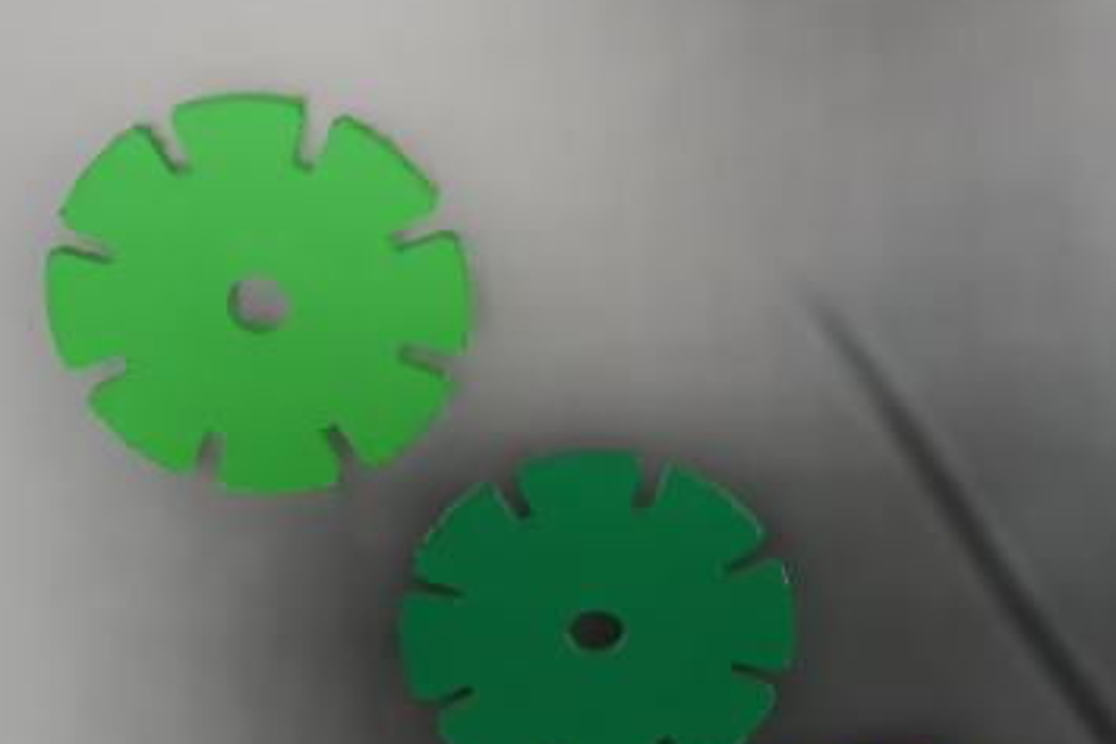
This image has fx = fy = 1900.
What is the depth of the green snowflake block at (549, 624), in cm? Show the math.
True span ≈ 3.3 cm
Edge pixels: (397, 624), (793, 624)
Span in the image = 793 - 397 = 396 px
Distance = focal length * true span / span in the image = 1900 * 3.3 / 396 = 15.8 cm
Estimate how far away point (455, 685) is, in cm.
15.9
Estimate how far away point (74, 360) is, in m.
0.148
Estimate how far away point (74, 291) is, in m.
0.146
